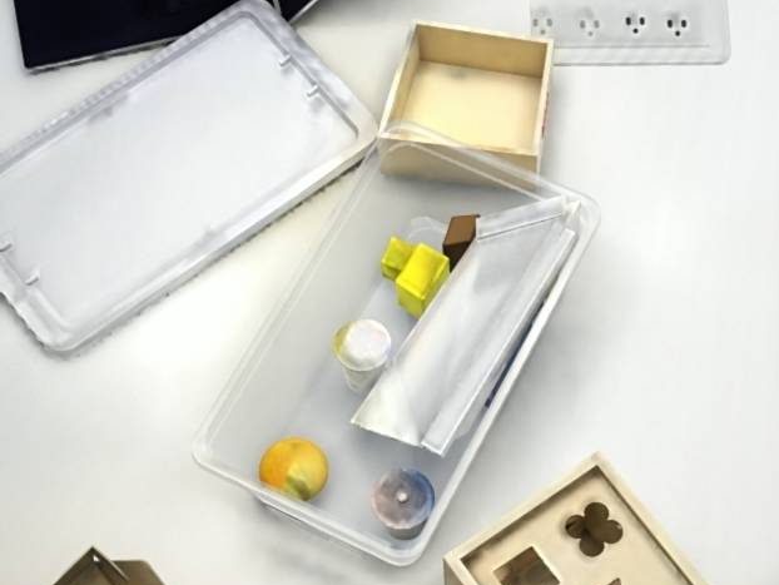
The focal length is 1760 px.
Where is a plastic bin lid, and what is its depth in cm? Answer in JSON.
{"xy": [234, 114], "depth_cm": 153.8}
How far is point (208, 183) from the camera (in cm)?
151.0
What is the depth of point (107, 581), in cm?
126.2
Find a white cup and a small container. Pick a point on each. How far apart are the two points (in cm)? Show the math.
White cup: pixel (355, 355), depth ≈ 138.2 cm
Small container: pixel (406, 509), depth ≈ 133.9 cm
Offset across the image ≈ 12.4 cm
Depth offset = 138.2 − 133.9 = 4.3 cm
Straight-line distance = √(offset across the image² + depth offset²) = √(12.4² + 4.3²) = 13.1 cm
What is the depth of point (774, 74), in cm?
157.0
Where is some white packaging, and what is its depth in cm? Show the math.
Pixel: (407, 401)
Edges: (399, 442), (551, 198)
Size in the image = √((551 − 399)² + (442 − 198)²) = 287 px
Actual size ≈ 22.0 cm
Depth = focal length × actual size ÷ size in the image = 1760 × 22.0 ÷ 287 = 134.9 cm
